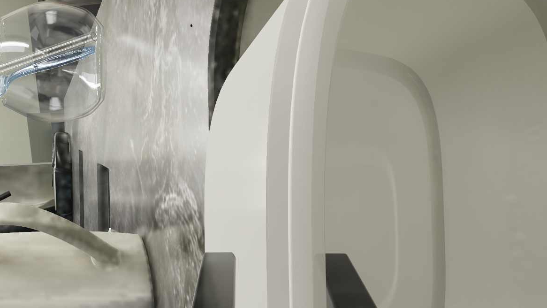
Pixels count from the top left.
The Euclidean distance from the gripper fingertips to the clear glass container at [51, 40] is 0.44 meters.
